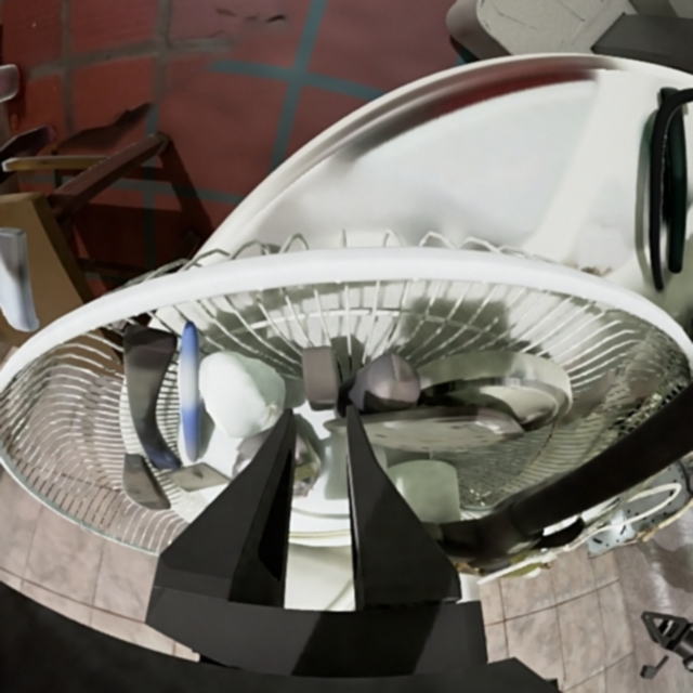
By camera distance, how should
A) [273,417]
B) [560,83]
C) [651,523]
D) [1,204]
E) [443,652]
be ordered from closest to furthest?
1. [443,652]
2. [560,83]
3. [273,417]
4. [651,523]
5. [1,204]

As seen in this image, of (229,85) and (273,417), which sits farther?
(229,85)

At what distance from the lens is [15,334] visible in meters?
0.485

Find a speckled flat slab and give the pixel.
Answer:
[402, 432]

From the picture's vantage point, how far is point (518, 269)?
0.050 m

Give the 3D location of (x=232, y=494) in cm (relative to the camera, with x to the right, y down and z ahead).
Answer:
(-3.0, 3.8, 8.3)

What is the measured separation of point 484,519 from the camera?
0.189 m

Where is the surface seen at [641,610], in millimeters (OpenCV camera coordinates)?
(976, 872, 634)

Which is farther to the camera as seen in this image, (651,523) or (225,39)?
(225,39)

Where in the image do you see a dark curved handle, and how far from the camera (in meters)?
[143,344], 0.107 meters

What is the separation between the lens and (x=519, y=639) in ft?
2.145

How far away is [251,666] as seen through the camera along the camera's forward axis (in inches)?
1.86

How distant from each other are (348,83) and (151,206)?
1.922 feet

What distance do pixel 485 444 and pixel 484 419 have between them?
7.4 cm

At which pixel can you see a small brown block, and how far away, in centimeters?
(316,379), 13.6 centimeters

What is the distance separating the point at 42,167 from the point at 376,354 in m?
0.838

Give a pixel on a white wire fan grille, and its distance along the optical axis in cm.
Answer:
(361, 260), 4.8 cm

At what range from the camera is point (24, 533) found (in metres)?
0.517

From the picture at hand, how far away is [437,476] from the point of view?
24.0 cm

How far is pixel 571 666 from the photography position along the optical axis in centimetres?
58.3

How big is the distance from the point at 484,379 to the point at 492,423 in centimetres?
2.3
